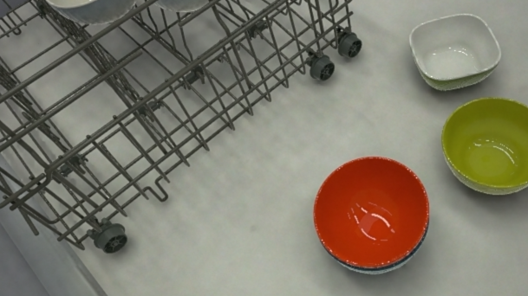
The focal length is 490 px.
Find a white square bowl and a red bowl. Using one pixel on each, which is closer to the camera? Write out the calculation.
White square bowl: pixel (466, 39), depth: about 64.5 cm
Red bowl: pixel (370, 226), depth: about 52.4 cm
Compare the depths: 52.4 < 64.5
Closer to the camera: red bowl
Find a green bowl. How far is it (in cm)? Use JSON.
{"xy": [472, 139], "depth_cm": 57.0}
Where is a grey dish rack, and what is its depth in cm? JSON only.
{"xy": [104, 240], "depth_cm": 53.6}
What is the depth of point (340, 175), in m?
0.512
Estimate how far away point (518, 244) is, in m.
0.508
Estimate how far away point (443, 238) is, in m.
0.523
